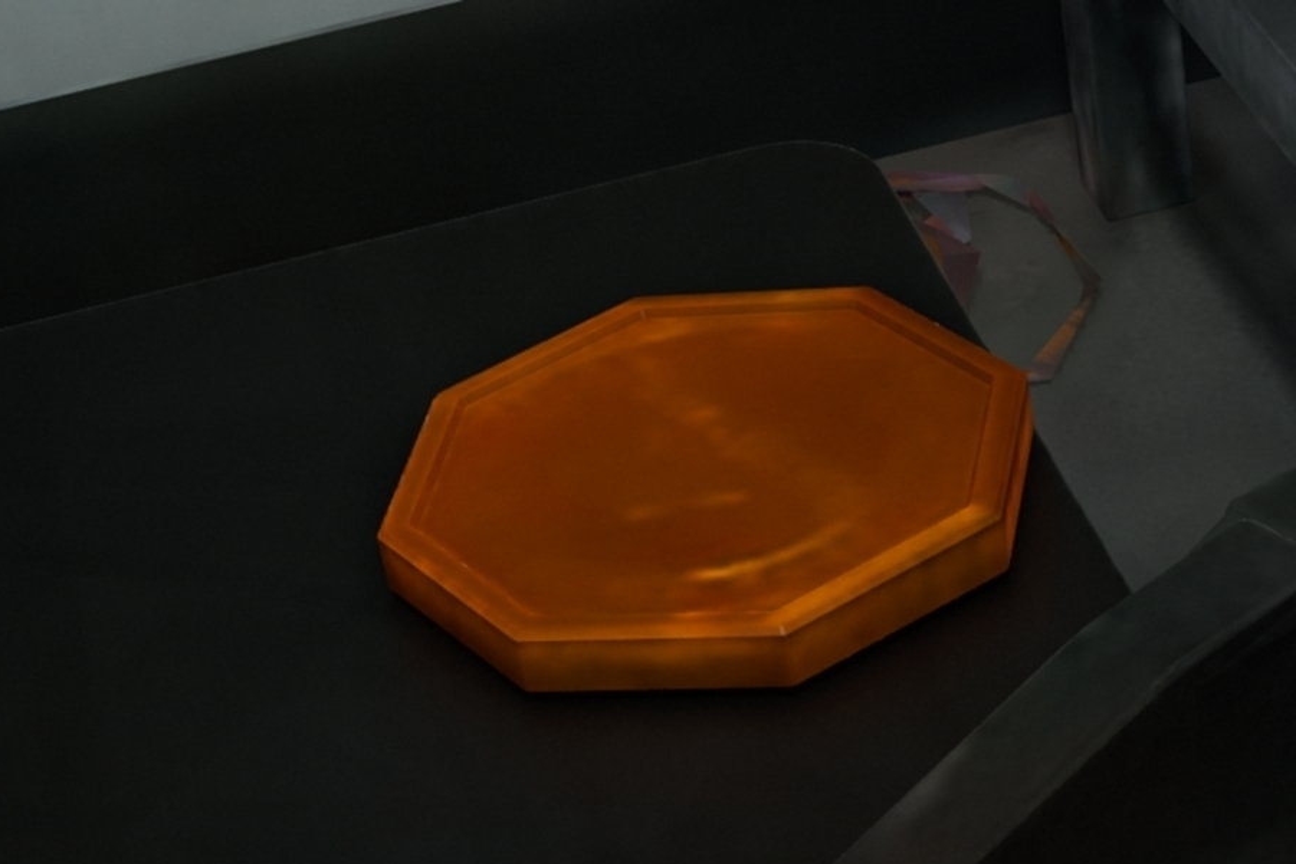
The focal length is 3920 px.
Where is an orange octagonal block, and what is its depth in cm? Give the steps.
Pixel: (633, 447)
Edge pixels: (389, 507), (1024, 478)
Apparent span = √((1024 − 389)² + (507 − 478)²) = 636 px
Actual span ≈ 6.4 cm
Depth = focal length × actual span / apparent span = 3920 × 6.4 / 636 = 39.4 cm
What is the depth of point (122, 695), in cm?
39.0
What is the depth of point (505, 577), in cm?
38.3
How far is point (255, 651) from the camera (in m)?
0.39
